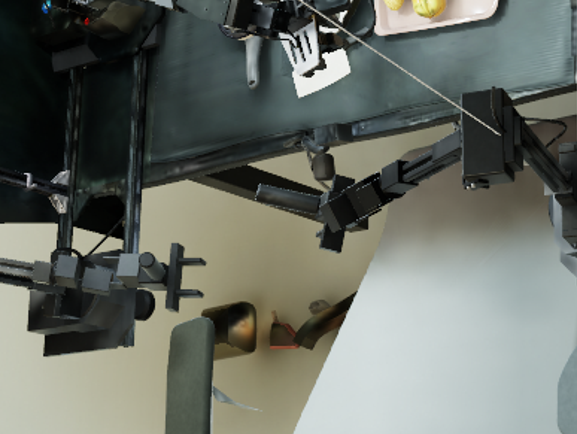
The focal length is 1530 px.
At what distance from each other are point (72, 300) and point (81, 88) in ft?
1.48

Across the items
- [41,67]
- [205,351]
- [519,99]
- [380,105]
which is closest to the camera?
[519,99]

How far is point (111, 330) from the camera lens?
2.50 metres

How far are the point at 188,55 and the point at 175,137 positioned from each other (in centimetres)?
14.1

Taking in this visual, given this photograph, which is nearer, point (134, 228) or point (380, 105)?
point (380, 105)

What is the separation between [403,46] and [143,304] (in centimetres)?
60.4

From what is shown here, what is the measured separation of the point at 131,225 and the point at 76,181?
20.2 centimetres

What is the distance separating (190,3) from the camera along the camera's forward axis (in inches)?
83.90

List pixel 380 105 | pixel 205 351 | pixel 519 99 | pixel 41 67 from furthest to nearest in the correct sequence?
pixel 41 67
pixel 205 351
pixel 380 105
pixel 519 99

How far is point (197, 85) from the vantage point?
2.53 meters

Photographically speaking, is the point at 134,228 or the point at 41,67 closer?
the point at 134,228

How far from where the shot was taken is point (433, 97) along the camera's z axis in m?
2.20

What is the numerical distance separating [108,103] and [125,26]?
5.72 inches

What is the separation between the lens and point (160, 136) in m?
2.56

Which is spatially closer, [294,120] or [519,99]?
[519,99]

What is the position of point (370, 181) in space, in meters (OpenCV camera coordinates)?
(0.099, -0.043, 1.853)

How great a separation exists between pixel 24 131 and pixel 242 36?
45.8 cm

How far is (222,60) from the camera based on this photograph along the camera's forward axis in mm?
2502

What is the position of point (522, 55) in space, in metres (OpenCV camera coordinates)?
(0.320, -0.220, 2.109)

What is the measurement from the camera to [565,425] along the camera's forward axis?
84.06 inches

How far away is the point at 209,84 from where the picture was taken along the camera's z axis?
2512 mm

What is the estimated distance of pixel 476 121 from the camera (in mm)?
1654

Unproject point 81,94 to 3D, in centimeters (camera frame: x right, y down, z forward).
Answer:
(-36.8, -21.7, 272.4)
